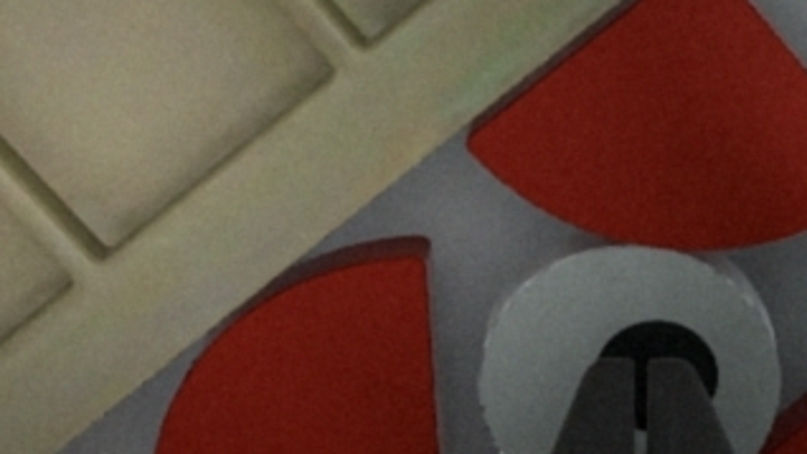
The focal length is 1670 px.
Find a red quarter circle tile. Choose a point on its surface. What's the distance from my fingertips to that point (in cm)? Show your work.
Where the fingertips would meet: at (640, 414), depth ≈ 12.8 cm
Red quarter circle tile: at (338, 386), depth ≈ 13.7 cm
Forward = object depth - fingertip depth = 13.7 - 12.8 = 0.9 cm
Right of the fingertips ≈ -2.5 cm
Down from the fingertips ≈ -0.1 cm
Distance = √(forward² + right² + down²) = √(0.9² + (-2.5)² + (-0.1)²) = 2.7 cm
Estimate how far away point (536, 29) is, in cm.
12.8
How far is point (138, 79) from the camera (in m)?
0.132
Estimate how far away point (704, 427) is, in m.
0.113
